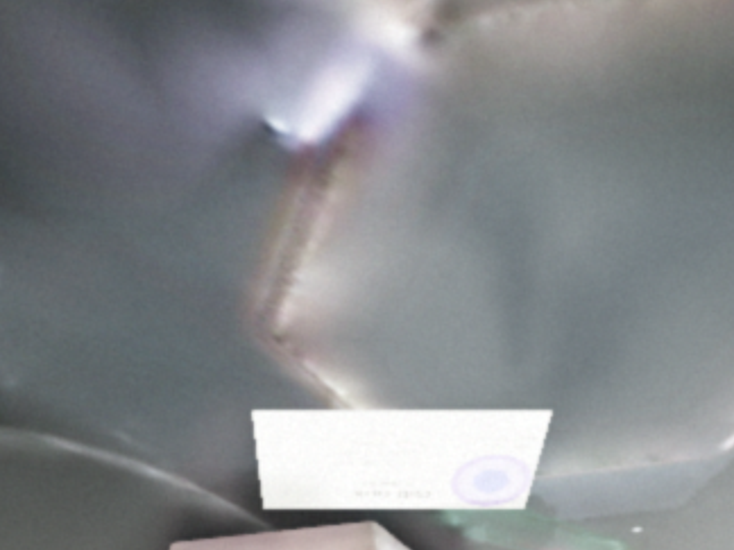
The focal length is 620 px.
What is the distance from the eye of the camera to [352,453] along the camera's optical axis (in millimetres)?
198

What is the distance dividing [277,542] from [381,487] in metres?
0.05

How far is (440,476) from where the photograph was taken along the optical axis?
0.20 meters

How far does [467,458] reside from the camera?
20.1cm

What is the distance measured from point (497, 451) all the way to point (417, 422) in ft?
0.10

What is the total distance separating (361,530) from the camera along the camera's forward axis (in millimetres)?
216

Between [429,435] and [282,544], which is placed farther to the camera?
[282,544]

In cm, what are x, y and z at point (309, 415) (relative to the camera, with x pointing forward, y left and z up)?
(18.8, 1.8, -4.6)

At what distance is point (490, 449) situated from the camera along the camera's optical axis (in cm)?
19.9

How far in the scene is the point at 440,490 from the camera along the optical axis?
0.686 ft

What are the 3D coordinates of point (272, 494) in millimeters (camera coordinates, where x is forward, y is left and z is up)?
(208, 33, -79)

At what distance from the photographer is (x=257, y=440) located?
19.3 cm

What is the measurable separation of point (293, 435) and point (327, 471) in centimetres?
2.1

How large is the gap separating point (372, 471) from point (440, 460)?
2.3 cm

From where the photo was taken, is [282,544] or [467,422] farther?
[282,544]

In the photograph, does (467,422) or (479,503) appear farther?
(479,503)

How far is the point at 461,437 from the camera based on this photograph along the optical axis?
0.641 ft

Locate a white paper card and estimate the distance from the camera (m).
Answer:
(433, 460), 0.201 m
